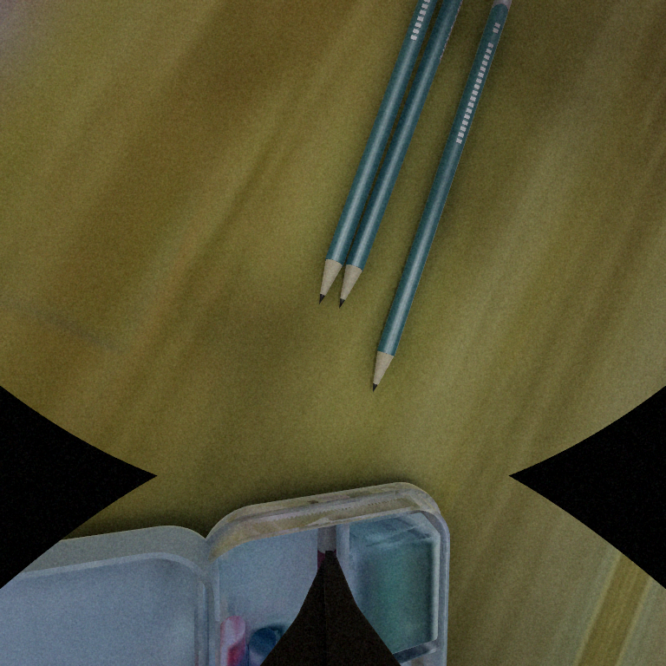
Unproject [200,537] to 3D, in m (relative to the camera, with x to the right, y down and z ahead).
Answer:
(-0.044, 0.068, 0.094)

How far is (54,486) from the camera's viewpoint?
1.4 centimetres

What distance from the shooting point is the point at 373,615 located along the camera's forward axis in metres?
0.10

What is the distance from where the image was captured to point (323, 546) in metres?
0.11

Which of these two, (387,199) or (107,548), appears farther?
(387,199)

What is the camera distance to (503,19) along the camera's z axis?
119 millimetres

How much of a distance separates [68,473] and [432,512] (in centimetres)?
12.2

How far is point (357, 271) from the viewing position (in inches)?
4.24

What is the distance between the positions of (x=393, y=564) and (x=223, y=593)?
0.208 ft

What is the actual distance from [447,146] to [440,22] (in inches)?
1.81

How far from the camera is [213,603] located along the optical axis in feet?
0.28

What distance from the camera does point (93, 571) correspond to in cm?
8.7

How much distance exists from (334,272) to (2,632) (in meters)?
0.15

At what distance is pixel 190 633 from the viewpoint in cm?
9.4

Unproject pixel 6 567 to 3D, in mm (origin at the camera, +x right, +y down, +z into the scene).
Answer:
(-12, 9, 11)

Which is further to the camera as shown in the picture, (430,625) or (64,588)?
(430,625)

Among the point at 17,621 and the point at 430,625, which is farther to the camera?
the point at 430,625
